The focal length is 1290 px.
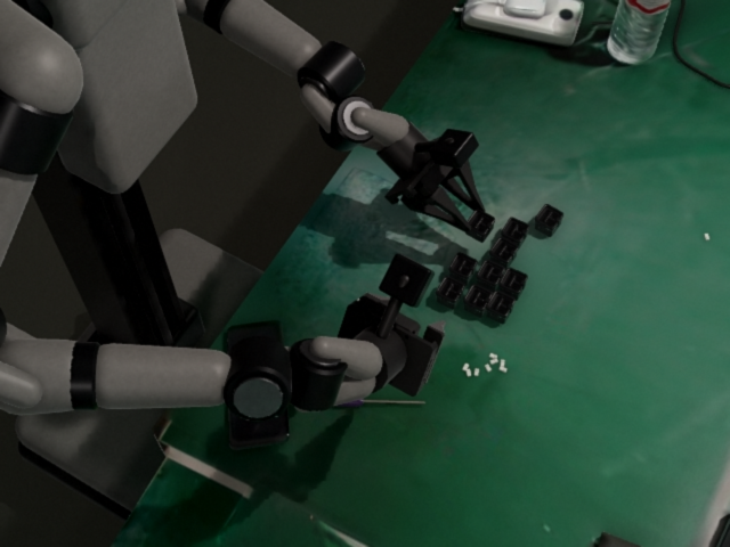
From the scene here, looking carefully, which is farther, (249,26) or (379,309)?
(249,26)

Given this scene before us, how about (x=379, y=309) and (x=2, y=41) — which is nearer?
(x=2, y=41)

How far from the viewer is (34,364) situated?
118.1cm

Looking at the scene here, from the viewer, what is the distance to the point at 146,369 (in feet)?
3.913

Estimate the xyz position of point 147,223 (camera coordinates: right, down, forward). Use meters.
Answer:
(-0.306, -0.070, 1.823)

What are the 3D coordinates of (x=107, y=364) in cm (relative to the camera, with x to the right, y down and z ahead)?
(-23.7, 8.4, 119.0)

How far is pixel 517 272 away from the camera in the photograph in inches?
62.96

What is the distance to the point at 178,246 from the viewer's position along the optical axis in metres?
2.287

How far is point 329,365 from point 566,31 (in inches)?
29.84

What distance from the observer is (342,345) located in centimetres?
124.7

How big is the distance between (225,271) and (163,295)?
0.845 ft

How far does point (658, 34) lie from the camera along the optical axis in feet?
5.694

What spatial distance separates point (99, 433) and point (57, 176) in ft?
2.049

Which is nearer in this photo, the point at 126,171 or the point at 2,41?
the point at 2,41

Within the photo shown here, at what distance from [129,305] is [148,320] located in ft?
0.322

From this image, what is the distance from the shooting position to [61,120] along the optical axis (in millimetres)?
1095

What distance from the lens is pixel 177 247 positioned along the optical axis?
7.498 ft
